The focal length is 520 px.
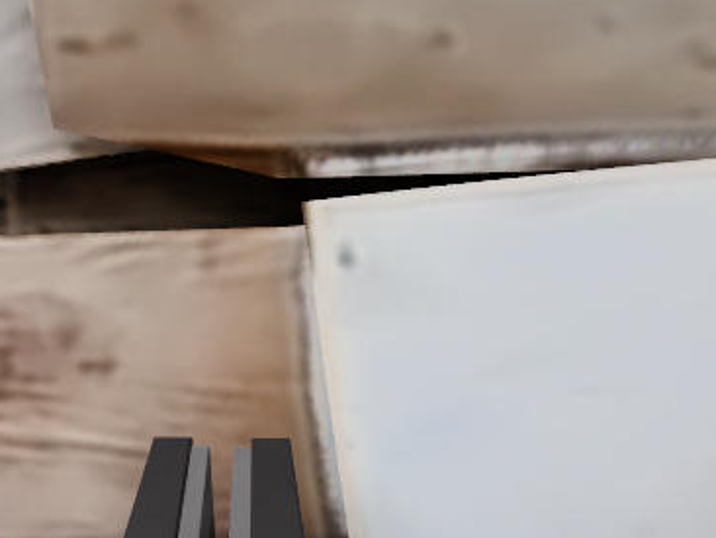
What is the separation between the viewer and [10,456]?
0.09m

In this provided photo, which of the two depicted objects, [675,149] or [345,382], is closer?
[345,382]

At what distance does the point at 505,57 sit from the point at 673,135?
0.121ft

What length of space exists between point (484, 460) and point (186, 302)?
0.07 m

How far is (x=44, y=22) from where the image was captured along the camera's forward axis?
0.09 metres

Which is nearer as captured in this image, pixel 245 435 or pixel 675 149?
pixel 245 435

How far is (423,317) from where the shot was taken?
0.331ft

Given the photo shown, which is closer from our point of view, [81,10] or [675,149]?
[81,10]

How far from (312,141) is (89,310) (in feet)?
0.18

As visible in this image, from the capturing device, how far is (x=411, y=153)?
0.359ft

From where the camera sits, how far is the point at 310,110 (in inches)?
4.12

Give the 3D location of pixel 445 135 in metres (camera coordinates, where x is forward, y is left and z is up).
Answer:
(0.110, -0.015, 0.025)

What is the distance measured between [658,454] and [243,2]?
11.4 cm

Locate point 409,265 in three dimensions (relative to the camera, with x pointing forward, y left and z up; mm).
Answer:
(102, -9, 0)

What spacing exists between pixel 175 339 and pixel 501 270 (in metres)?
0.06

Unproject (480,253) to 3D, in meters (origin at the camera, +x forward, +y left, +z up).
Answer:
(0.105, -0.022, 0.002)

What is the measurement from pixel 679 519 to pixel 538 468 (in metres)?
0.03

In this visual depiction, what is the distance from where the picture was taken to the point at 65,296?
96 mm

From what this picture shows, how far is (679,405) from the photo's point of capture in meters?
0.11

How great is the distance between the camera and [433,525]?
3.80 inches

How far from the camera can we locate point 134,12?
9.5 cm
